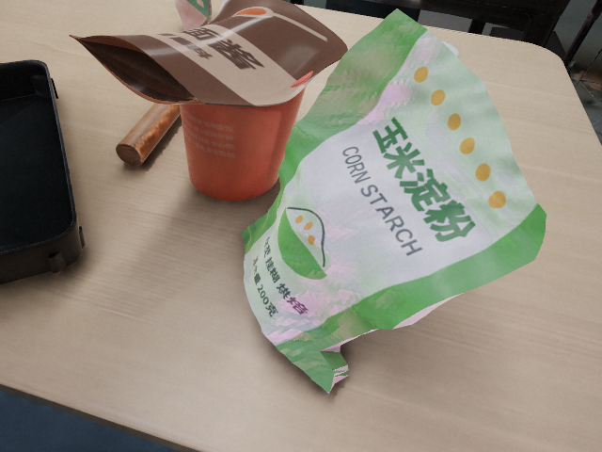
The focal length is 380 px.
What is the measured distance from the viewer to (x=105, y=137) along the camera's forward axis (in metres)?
0.40

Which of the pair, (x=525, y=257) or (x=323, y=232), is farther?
(x=323, y=232)

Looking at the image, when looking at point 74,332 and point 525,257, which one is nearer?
point 525,257

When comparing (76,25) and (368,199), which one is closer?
(368,199)

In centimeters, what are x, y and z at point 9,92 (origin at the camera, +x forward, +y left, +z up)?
(42.2, 31.9, 14.6)

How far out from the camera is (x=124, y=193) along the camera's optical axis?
13.63 inches

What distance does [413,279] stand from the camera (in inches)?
7.77

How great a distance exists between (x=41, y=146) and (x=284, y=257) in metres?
0.30

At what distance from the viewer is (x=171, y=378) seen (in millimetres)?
241

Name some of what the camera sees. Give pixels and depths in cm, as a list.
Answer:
- brown wooden rolling pin (133, 148): 35.2 cm
- brown pouch (171, 72): 21.4 cm

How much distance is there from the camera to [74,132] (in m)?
0.40

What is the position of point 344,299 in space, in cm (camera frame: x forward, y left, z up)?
(22.0, -2.5, -4.2)

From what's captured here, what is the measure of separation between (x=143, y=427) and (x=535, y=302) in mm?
288

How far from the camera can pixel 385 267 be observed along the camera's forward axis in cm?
20.5

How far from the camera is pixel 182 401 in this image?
23.3cm

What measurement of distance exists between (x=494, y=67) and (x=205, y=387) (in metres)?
0.58

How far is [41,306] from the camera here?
0.879 ft

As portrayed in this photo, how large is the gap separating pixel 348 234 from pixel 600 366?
0.21 m
